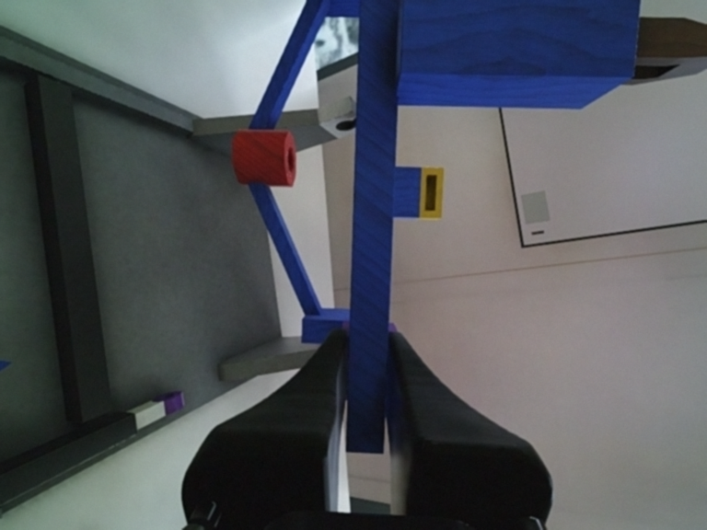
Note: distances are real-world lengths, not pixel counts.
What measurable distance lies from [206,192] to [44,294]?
0.579ft

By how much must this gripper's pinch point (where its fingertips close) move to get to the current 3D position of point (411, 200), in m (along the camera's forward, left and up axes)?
(0.201, -0.056, 0.101)

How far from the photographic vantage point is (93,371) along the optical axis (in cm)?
21.5

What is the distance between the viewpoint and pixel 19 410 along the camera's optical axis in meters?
0.194

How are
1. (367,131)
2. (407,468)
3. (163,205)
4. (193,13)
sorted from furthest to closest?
(193,13), (163,205), (367,131), (407,468)

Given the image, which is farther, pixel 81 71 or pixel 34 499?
pixel 81 71

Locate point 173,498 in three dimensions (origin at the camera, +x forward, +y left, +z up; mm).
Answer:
(280, 163, -211)

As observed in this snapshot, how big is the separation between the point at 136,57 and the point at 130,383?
30.6cm

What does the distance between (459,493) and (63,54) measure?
369 millimetres

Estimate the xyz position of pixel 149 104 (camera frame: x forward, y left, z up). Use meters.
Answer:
(0.288, 0.189, 0.149)

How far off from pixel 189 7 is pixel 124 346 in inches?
15.54

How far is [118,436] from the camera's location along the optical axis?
22.1cm

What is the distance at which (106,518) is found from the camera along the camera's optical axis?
23.4 cm

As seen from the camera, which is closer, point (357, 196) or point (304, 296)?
point (357, 196)

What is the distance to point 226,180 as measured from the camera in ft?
1.244

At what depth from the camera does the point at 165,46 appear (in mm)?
335

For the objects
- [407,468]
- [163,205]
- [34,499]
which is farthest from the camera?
[163,205]

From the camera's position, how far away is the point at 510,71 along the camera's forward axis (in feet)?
0.250

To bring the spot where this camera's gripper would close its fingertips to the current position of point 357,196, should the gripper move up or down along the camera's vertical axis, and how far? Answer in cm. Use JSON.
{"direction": "up", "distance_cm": 5.4}

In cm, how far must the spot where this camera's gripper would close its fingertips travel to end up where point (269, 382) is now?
33.5

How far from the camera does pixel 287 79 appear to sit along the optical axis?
0.654 ft

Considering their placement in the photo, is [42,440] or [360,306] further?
[42,440]

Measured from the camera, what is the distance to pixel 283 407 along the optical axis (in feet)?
0.208

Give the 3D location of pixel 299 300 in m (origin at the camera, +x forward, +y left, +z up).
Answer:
(0.209, 0.036, -0.024)

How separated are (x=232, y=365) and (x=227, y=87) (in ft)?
1.171

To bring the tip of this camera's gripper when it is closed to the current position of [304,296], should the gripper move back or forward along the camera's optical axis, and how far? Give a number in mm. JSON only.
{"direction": "forward", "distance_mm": 87}

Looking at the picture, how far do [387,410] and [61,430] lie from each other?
245mm
